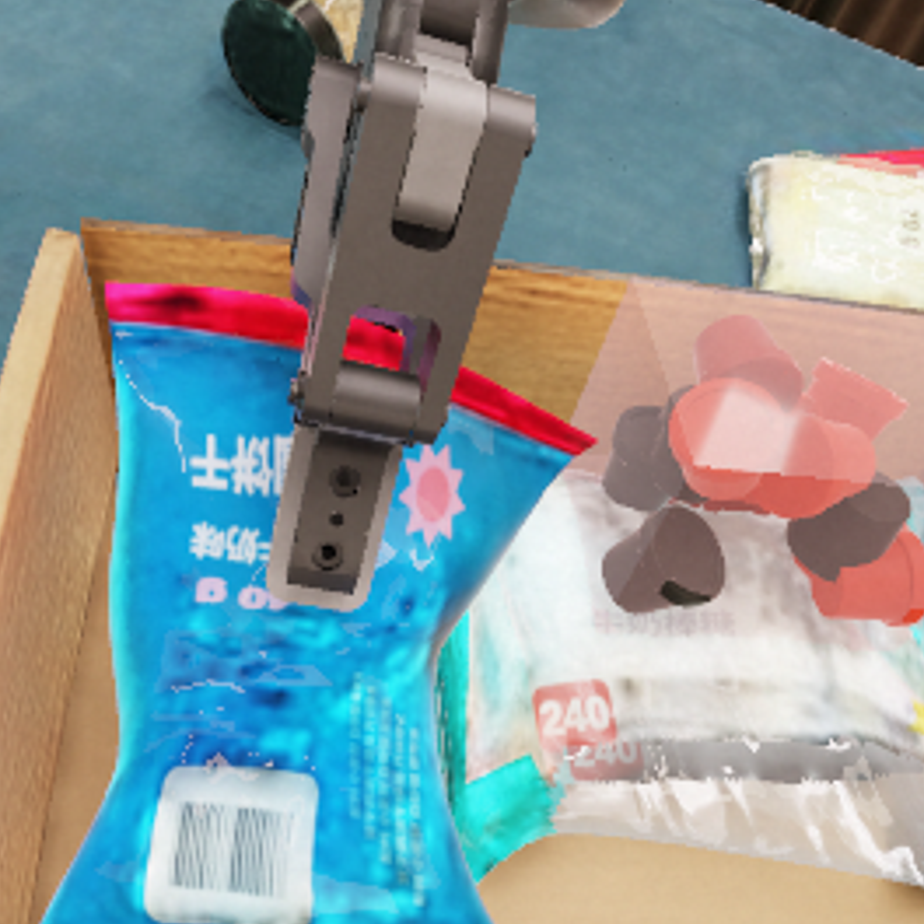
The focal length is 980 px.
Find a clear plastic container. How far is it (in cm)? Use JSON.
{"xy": [775, 418], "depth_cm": 27.9}
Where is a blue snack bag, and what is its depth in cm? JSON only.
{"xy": [292, 785], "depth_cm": 21.7}
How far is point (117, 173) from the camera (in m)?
0.494
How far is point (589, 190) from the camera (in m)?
0.539
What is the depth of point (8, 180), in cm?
48.1
